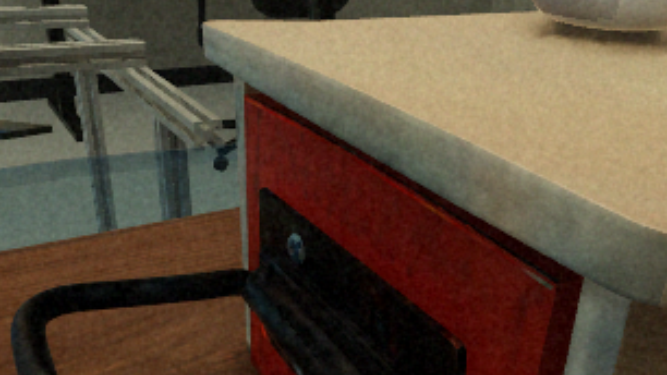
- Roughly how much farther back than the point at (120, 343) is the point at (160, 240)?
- 0.073 m
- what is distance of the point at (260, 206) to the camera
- 0.184 m
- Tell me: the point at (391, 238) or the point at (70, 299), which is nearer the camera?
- The point at (391, 238)
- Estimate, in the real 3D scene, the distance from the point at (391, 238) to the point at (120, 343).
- 0.134 m
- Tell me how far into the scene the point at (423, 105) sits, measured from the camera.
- 0.116 m
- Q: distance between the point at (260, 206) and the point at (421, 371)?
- 0.075 m
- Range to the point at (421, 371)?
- 0.124 m
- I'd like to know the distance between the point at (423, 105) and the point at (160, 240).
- 0.209 m
